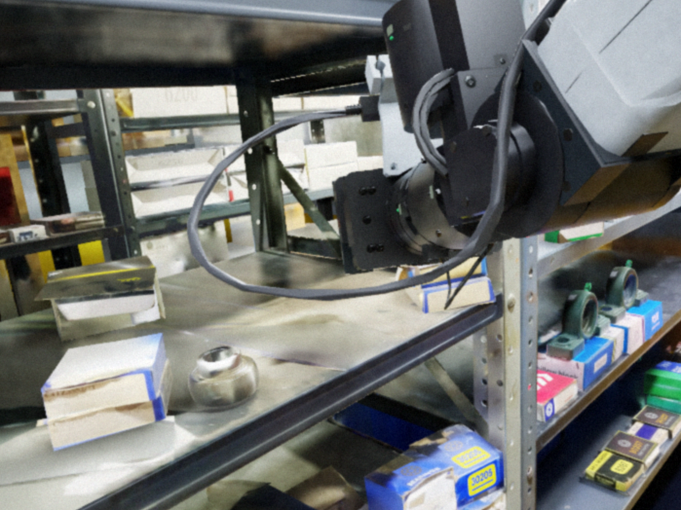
range the blue box at [416, 501] to the flat dark brown box at [658, 416] (metres): 0.792
closer to camera (the flat dark brown box at [658, 416] vs point [570, 54]): point [570, 54]
nearer the camera, the roller bearing box at [111, 424] or the blue box at [416, 501]: roller bearing box
viewer distance to point [468, 226] (metres): 0.273
